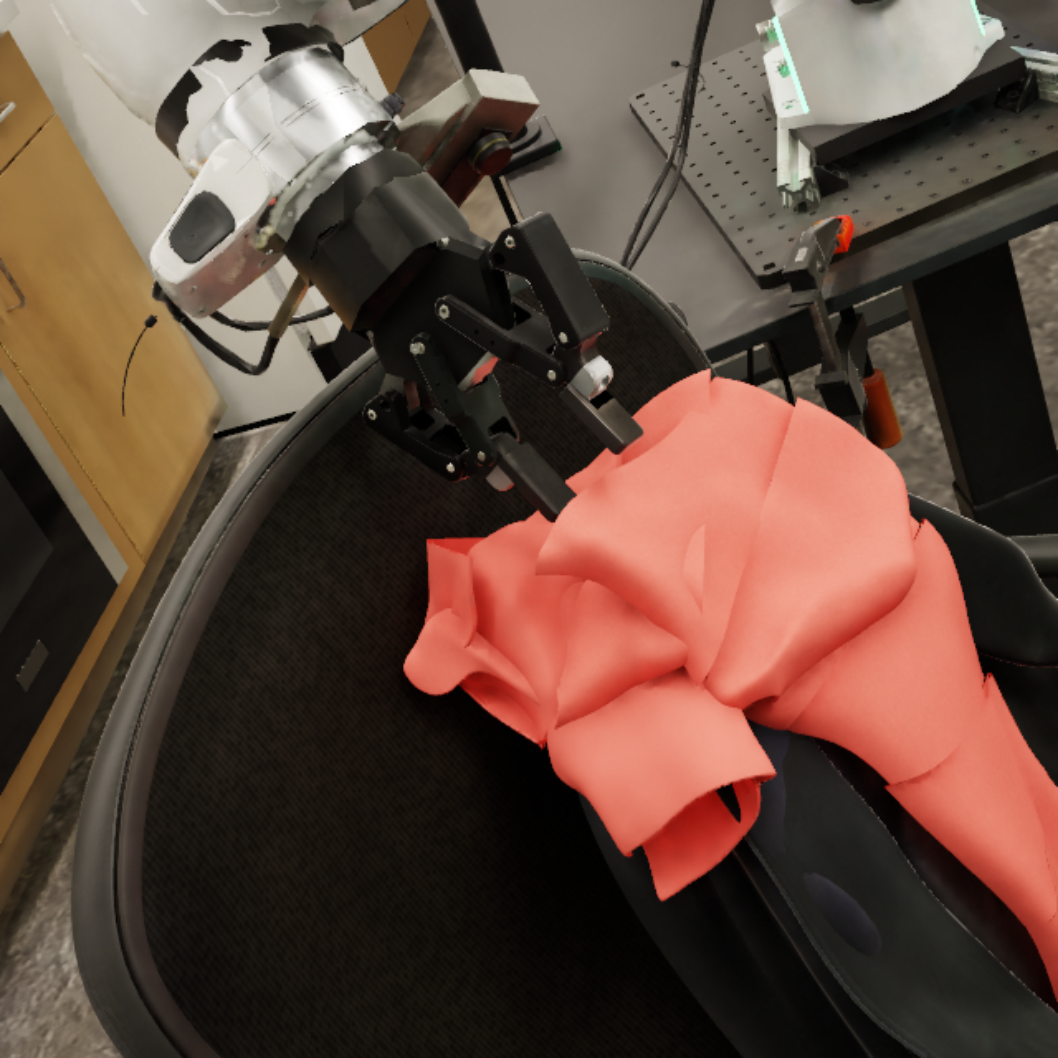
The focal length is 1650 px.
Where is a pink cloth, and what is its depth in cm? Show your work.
Position in the image: (587, 668)
Opposite edges: (651, 874), (942, 540)
Apparent span = sqrt((942 - 651)**2 + (874 - 540)**2) = 443 px
Actual span ~ 21.6 cm
Distance from the camera = focal length * actual span / apparent span = 1650 * 21.6 / 443 = 80.5 cm
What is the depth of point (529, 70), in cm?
178.8
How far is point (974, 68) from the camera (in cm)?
123.8
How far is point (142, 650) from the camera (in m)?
0.70
